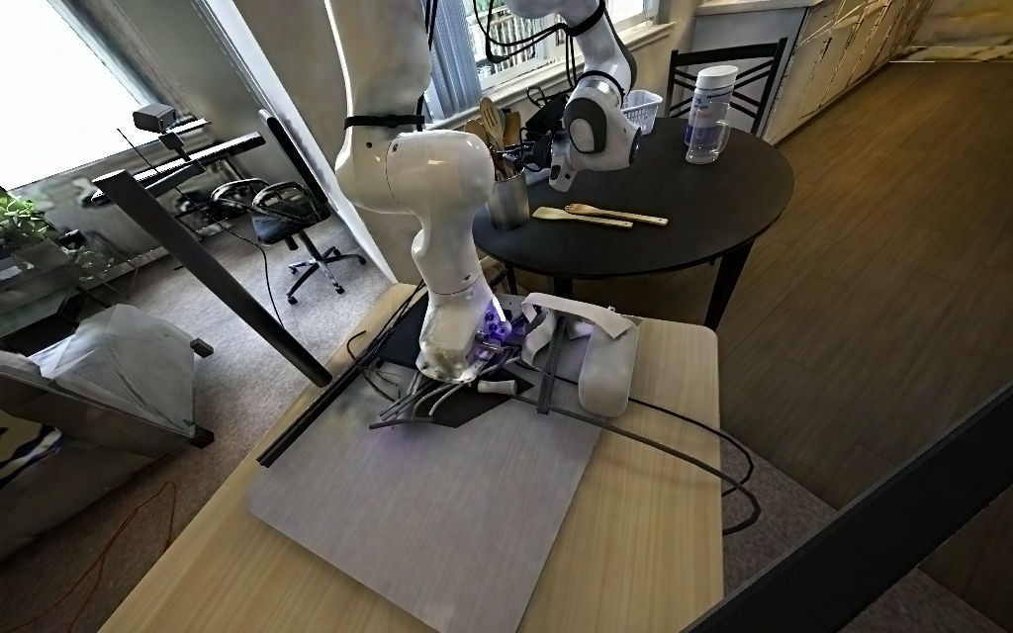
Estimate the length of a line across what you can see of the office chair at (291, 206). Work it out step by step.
Physical span ≈ 46.6 cm
Edge pixels: (255, 230), (321, 188)
Span in the image = √((321 - 255)² + (230 - 188)²) = 78 px
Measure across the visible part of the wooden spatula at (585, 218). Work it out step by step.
Physical span ≈ 29.7 cm
Edge pixels: (535, 211), (631, 225)
Span in the image = √((631 - 535)² + (225 - 211)²) = 97 px
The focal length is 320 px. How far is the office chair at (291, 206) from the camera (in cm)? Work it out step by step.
Distance from the camera = focal length × physical span / span in the image = 320 × 46.6 / 78 = 191.2 cm
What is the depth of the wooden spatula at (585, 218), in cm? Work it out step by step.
Distance from the camera = focal length × physical span / span in the image = 320 × 29.7 / 97 = 98.0 cm
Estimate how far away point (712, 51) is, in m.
1.474
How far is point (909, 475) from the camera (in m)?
0.114
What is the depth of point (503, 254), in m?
0.913
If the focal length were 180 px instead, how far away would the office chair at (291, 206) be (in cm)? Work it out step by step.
Distance from the camera = focal length × physical span / span in the image = 180 × 46.6 / 78 = 107.5 cm
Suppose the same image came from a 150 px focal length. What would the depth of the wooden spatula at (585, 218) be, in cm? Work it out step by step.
Distance from the camera = focal length × physical span / span in the image = 150 × 29.7 / 97 = 45.9 cm
